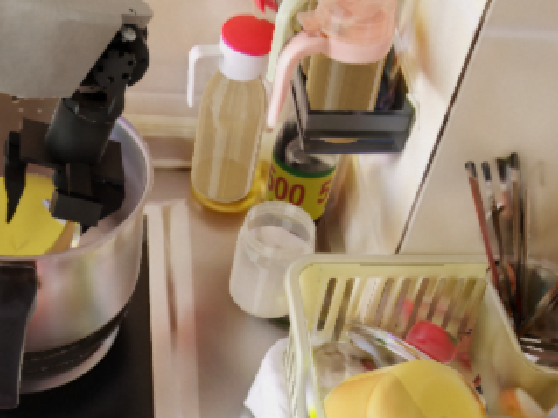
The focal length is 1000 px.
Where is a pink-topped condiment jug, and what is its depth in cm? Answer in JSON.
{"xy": [338, 69], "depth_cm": 93.2}
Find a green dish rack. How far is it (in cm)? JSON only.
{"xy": [515, 390], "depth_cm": 96.4}
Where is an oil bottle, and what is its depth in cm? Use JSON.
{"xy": [233, 161], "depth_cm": 124.3}
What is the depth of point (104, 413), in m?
1.050
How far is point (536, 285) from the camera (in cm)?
102.8
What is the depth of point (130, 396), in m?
1.069
